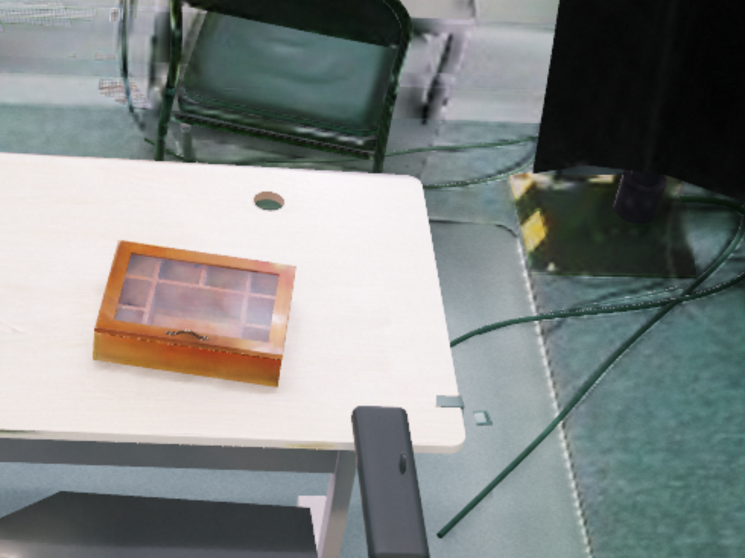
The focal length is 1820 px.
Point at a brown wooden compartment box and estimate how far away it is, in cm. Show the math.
Pixel: (178, 307)
Endpoints: (102, 299), (287, 326)
Span in pixels = sqrt((287 - 102)^2 + (326 - 299)^2) = 187 px
Real span: about 25.8 cm
Distance = focal length * real span / span in pixels = 1820 * 25.8 / 187 = 251.1 cm
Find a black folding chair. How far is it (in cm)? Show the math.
Pixel: (280, 28)
Endpoints: (170, 52), (402, 75)
Span in pixels = sqrt((402 - 170)^2 + (75 - 52)^2) = 233 px
Real span: about 42.8 cm
Distance = focal length * real span / span in pixels = 1820 * 42.8 / 233 = 334.3 cm
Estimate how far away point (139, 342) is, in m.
2.478
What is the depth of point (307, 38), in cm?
357.8
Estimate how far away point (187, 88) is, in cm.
341.1
